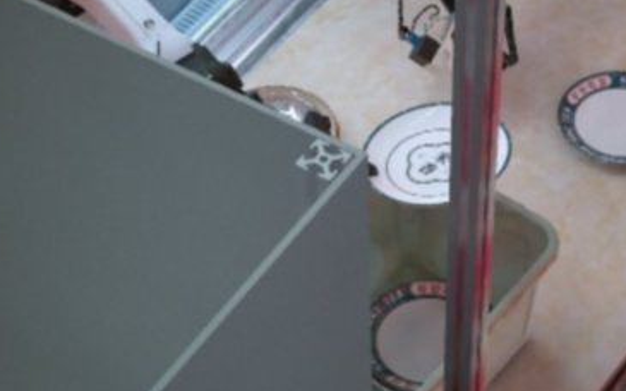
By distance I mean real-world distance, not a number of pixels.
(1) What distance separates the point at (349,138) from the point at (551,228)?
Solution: Around 1.5ft, point to point.
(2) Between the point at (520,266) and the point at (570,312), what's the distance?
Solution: Best guess: 0.4ft.
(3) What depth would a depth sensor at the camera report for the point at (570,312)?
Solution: I'd estimate 8.1ft.
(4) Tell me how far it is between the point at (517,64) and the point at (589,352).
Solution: Somewhere around 1.7ft.
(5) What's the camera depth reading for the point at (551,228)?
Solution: Somewhere near 7.6ft.
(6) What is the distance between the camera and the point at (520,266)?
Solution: Roughly 7.8ft.
